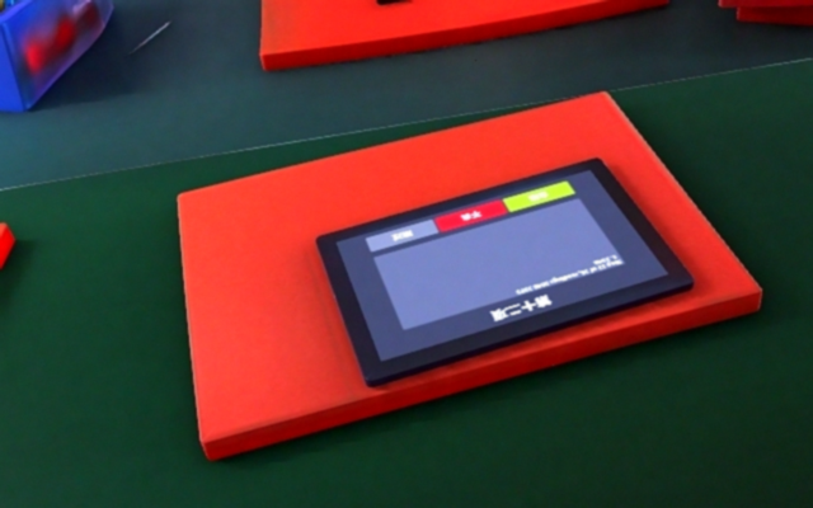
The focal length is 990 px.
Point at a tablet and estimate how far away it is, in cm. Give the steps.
Position in the image: (516, 247)
Opposite edges: (340, 313), (647, 219)
Span in the image = √((647 - 340)² + (313 - 219)²) = 321 px
True span ≈ 24.6 cm
Depth = focal length · true span / span in the image = 990 · 24.6 / 321 = 75.9 cm
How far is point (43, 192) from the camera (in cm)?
93.6
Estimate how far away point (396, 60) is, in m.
1.036
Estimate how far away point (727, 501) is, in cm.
60.7
